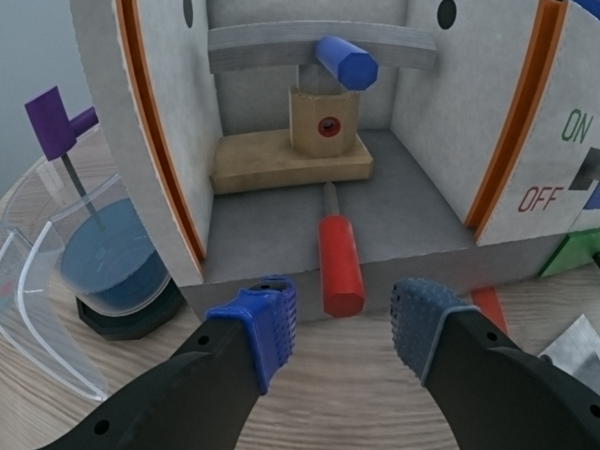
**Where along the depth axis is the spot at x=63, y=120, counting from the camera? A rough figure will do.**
about 8 cm

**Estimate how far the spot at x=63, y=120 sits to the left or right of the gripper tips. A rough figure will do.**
left 13 cm

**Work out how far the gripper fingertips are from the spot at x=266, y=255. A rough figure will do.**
about 4 cm

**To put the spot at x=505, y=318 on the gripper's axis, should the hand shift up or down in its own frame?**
down

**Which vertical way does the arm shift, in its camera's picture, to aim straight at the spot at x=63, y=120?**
up

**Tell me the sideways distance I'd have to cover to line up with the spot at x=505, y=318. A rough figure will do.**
right 11 cm

